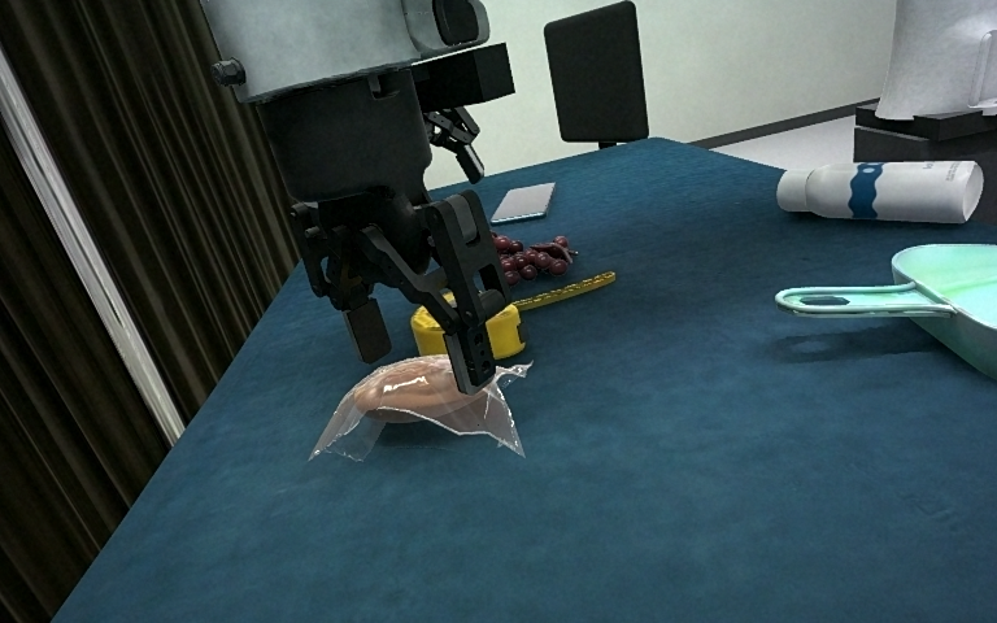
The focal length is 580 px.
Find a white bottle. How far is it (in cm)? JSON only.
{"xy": [949, 191], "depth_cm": 43.2}
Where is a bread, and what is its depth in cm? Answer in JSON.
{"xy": [438, 418], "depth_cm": 29.4}
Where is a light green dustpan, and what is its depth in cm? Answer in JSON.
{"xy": [943, 292], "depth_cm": 35.9}
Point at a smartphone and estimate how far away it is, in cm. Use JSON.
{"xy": [539, 195], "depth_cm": 79.8}
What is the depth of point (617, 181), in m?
0.81
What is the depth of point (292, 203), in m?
1.41
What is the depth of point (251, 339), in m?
0.55
